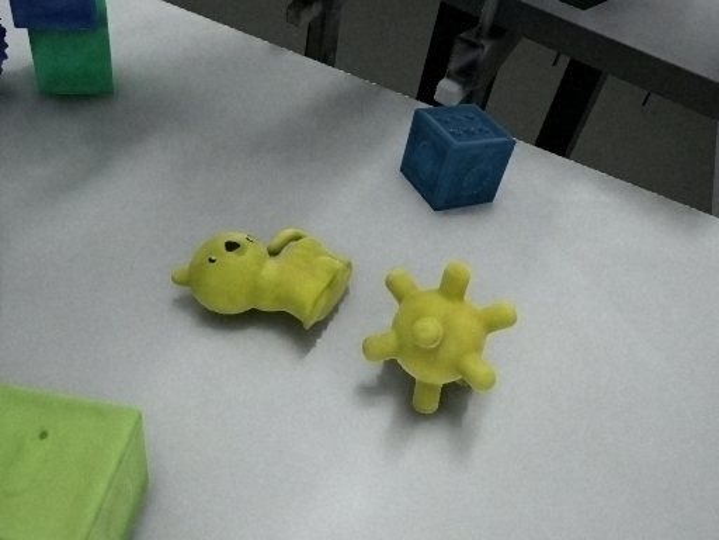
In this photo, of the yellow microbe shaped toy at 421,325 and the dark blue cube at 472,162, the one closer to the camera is the yellow microbe shaped toy.
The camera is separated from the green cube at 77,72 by 465 mm.
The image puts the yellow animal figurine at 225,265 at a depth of 312 mm.
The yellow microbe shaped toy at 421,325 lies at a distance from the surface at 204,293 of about 117 mm.
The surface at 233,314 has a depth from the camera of 339 mm.
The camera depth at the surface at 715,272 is 450 mm.
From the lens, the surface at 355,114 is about 531 mm away.
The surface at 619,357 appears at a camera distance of 367 mm.
